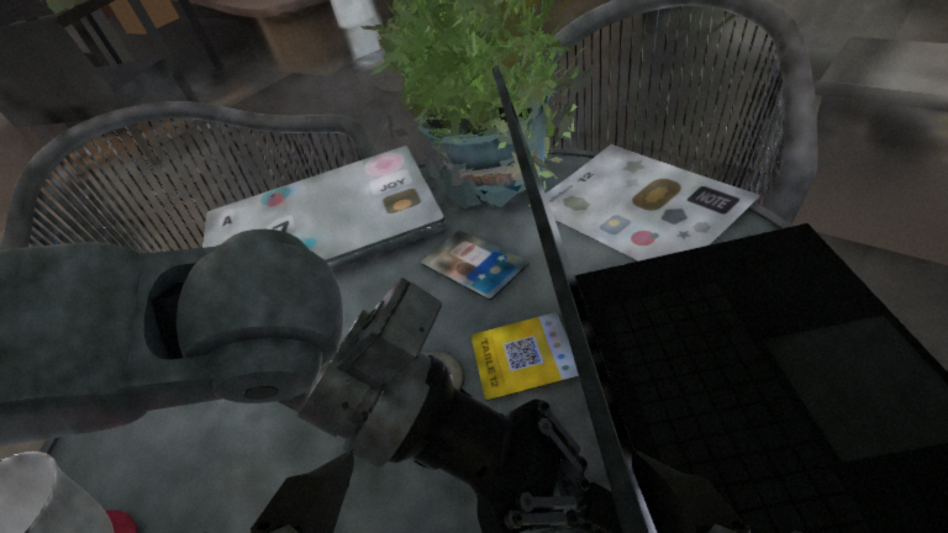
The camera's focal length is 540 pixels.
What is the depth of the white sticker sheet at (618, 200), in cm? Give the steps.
Actual size ~ 21.0 cm
Endpoints: (562, 181), (720, 235)
Size in the image = sqrt((720 - 562)**2 + (235 - 181)**2) = 167 px
Depth = focal length * actual size / size in the image = 540 * 21.0 / 167 = 67.9 cm
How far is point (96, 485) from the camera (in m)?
0.501
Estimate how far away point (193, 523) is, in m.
0.452
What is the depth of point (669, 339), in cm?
46.8
